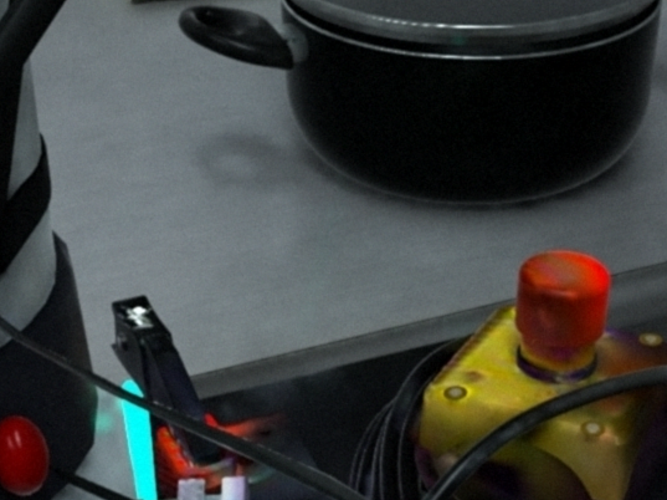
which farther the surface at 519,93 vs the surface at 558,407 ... The surface at 519,93
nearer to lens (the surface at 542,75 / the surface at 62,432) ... The surface at 62,432
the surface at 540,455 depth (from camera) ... 519 mm
